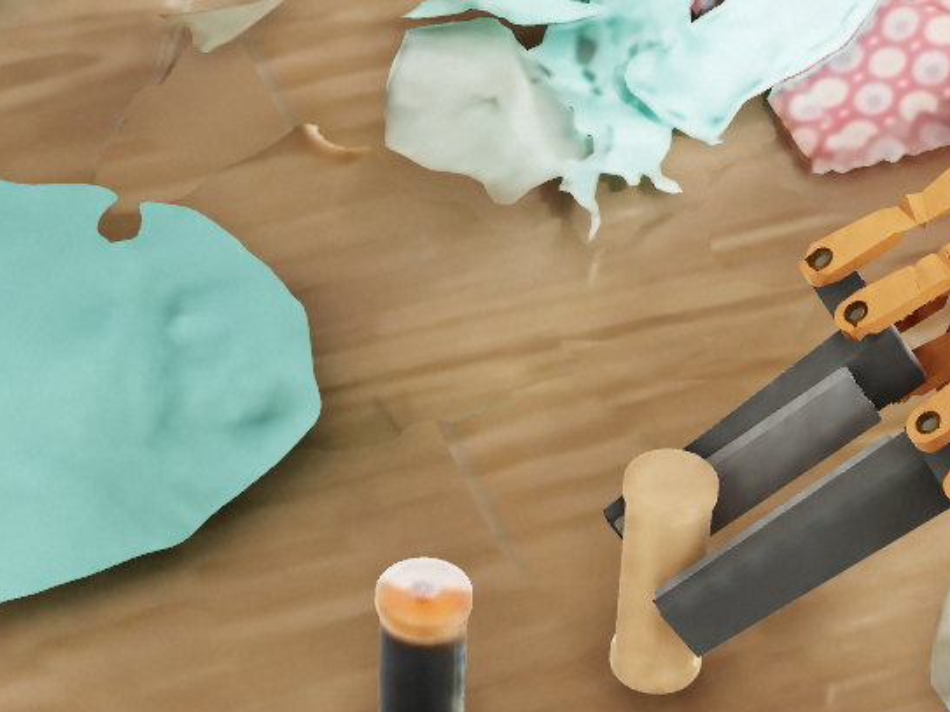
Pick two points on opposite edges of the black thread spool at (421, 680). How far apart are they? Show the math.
Actual size ≈ 1.9 cm
Endpoints: (379, 680), (465, 681)
Size in pixels = sqrt((465 - 379)^2 + (681 - 680)^2) = 86 px
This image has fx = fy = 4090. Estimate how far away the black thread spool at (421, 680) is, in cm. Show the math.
Depth = focal length * actual size / size in pixels = 4090 * 1.9 / 86 = 90.4 cm
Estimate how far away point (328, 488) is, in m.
0.985
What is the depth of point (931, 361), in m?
0.933
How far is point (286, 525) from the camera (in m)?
0.975
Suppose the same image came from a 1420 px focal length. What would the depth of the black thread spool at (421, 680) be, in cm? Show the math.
Depth = focal length * actual size / size in pixels = 1420 * 1.9 / 86 = 31.4 cm
